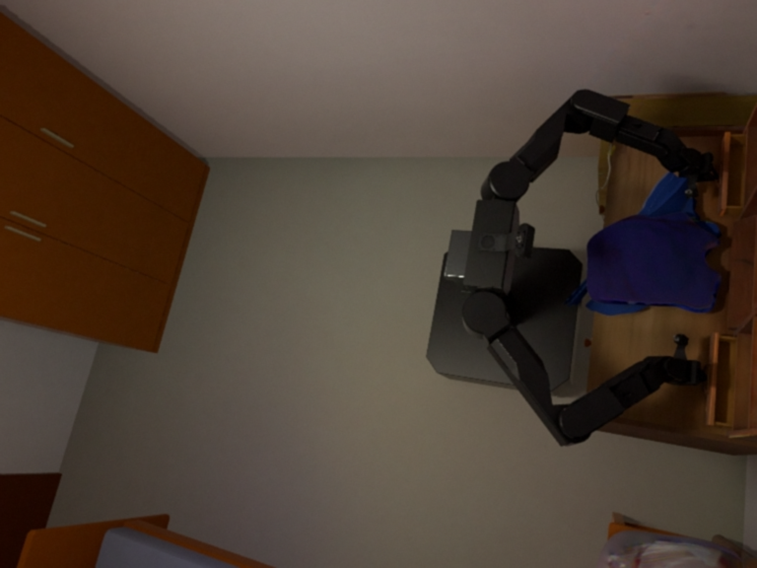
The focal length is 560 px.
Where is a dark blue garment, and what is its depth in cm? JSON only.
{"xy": [668, 260], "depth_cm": 165.2}
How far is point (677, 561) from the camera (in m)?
1.642
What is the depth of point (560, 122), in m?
1.684
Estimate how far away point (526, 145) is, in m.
1.676
